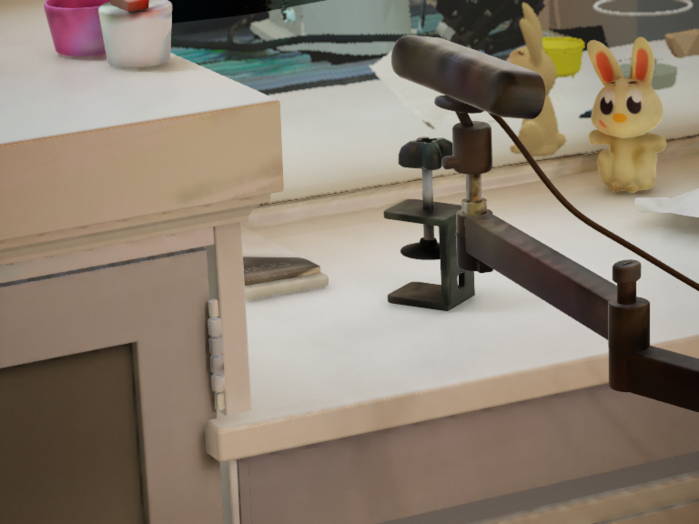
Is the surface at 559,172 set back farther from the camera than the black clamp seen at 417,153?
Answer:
Yes.
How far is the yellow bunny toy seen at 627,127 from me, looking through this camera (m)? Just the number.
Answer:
2.20
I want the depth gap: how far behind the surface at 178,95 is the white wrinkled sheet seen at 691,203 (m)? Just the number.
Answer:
0.42
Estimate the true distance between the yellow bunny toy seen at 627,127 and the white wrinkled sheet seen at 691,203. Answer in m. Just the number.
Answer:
0.13
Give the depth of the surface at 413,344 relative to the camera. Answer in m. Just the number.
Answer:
1.84
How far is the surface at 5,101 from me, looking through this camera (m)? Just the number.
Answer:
1.67
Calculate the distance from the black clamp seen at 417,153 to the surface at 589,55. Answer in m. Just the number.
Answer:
0.37
